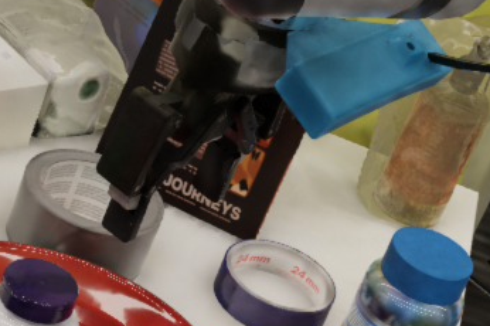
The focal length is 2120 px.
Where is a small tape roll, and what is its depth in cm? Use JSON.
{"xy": [234, 257], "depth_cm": 156.3}
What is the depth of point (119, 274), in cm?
149.7
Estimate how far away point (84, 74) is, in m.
1.619
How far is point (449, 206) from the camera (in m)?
1.779
